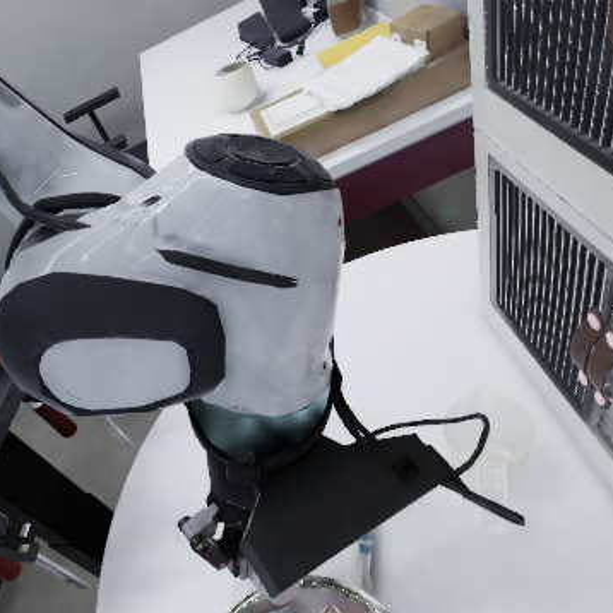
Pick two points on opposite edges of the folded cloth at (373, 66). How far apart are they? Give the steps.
True size: about 20.5 cm
Endpoints: (320, 101), (407, 44)
Size in pixels = sqrt((407 - 320)^2 + (101 - 44)^2) = 104 px
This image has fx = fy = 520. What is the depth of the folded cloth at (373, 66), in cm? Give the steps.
Depth = focal length * true size / size in pixels = 520 * 20.5 / 104 = 102.5 cm
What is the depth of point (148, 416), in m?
1.887
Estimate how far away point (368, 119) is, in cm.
106.8
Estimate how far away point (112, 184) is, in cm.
29.0
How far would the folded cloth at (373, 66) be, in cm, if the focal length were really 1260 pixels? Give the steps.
Depth = focal length * true size / size in pixels = 1260 * 20.5 / 104 = 248.4 cm
